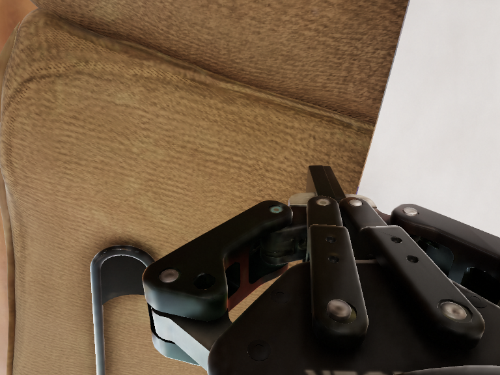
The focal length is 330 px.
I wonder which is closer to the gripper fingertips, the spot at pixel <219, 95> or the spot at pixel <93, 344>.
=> Pretty sure it's the spot at pixel <219, 95>.
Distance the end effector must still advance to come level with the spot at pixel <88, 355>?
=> Still 30 mm.
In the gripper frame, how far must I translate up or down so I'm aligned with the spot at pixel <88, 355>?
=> That's 180 mm down, gripper frame.
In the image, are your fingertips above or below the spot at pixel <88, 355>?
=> The fingertips appear above the spot at pixel <88, 355> in the image.
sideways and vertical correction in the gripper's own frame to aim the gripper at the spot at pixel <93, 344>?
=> The gripper should go 167 mm left and 166 mm down.
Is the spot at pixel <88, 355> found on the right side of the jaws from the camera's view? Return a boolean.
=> false
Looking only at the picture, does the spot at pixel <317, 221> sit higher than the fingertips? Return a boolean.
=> False.
